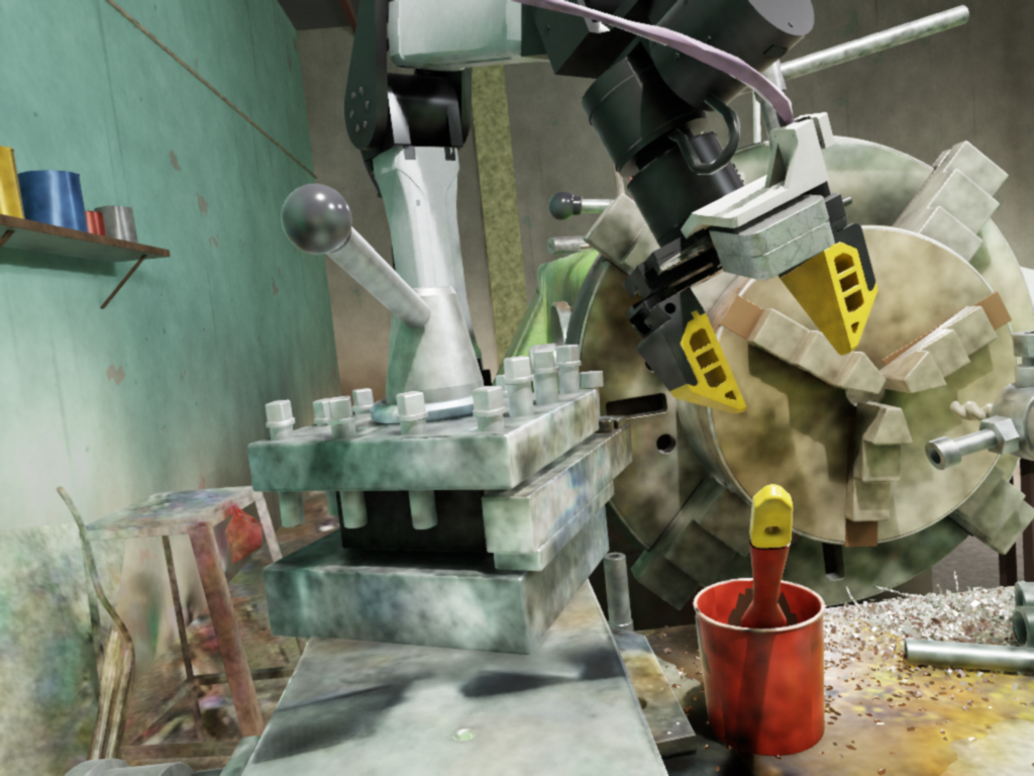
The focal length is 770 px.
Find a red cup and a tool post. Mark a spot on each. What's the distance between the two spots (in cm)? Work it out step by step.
Red cup: at (776, 705), depth ≈ 34.0 cm
Tool post: at (493, 513), depth ≈ 32.7 cm
Gap in the image plane ≈ 15.2 cm
Depth gap = 34.0 - 32.7 = 1.3 cm
Distance = √(gap in the image plane² + depth gap²) = √(15.2² + 1.3²) = 15.3 cm
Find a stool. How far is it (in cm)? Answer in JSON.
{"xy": [204, 513], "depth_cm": 168.6}
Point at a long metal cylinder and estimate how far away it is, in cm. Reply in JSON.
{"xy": [996, 653], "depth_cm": 39.5}
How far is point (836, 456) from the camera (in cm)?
55.2
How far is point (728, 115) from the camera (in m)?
0.380
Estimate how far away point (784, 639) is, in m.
0.335
